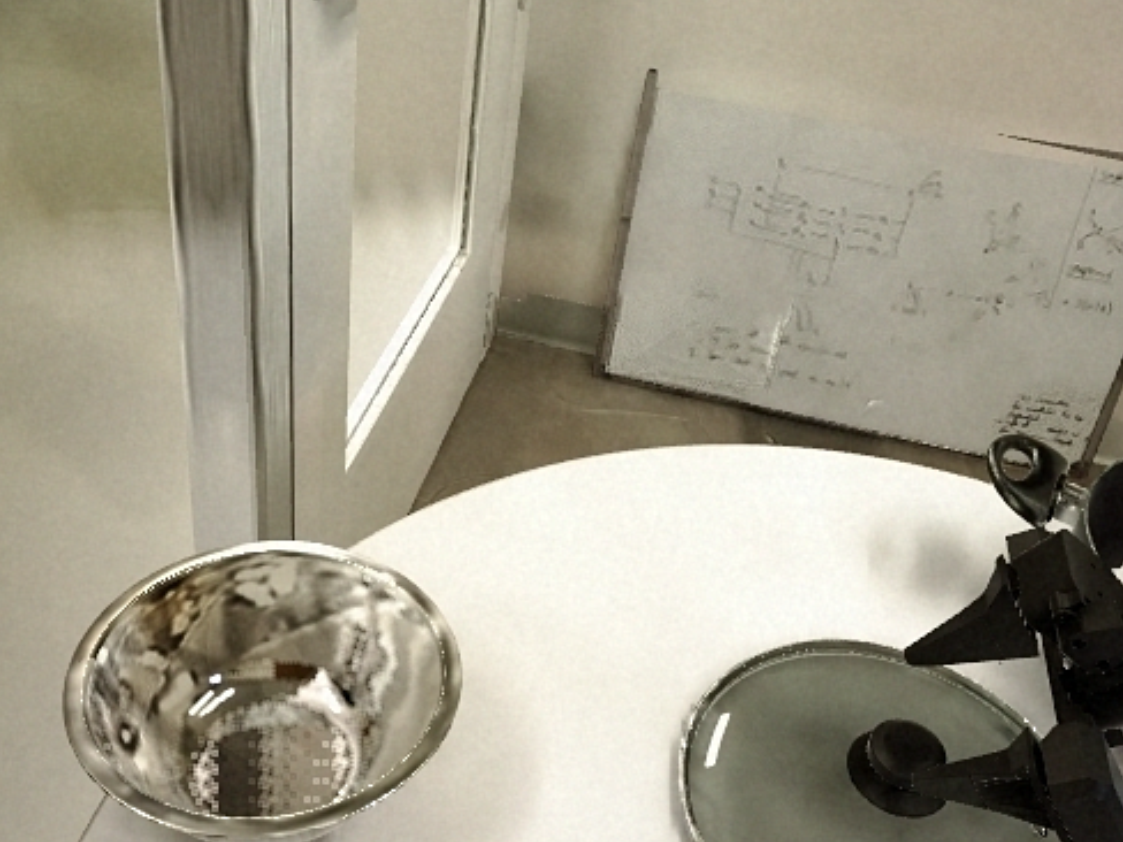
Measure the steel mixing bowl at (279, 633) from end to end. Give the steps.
True size ≈ 19.4 cm
Opposite edges: (103, 788), (420, 590)
Size in pixels = √((420 − 103)² + (788 − 590)²) = 374 px
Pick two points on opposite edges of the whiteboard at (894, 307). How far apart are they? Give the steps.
True size ≈ 54.2 cm
Opposite edges: (871, 436), (925, 140)
Size in pixels = √((925 − 871)² + (436 − 140)²) = 301 px
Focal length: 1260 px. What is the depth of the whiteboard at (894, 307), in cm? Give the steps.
Depth = focal length × true size ÷ size in pixels = 1260 × 54.2 ÷ 301 = 226.9 cm
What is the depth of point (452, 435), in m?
2.120
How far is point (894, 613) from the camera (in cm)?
88.2
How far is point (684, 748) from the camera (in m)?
0.745
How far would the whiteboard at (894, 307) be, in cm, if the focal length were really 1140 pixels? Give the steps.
Depth = focal length × true size ÷ size in pixels = 1140 × 54.2 ÷ 301 = 205.3 cm
